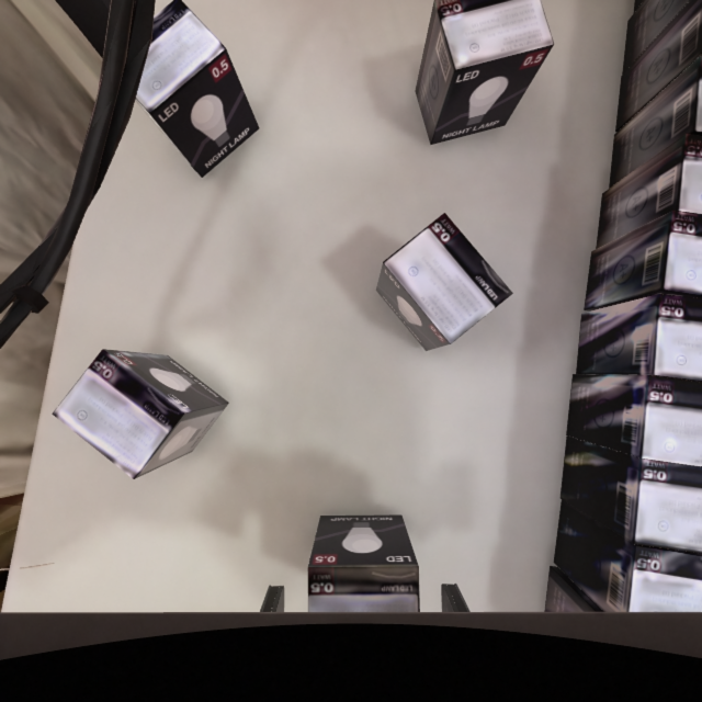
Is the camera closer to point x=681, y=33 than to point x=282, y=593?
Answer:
nope
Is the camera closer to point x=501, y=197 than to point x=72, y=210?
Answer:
nope
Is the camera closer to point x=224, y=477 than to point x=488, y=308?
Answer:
nope
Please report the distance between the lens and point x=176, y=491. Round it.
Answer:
22 centimeters
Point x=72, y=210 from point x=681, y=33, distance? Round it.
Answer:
30 centimeters
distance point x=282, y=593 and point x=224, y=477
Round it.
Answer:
9 centimeters
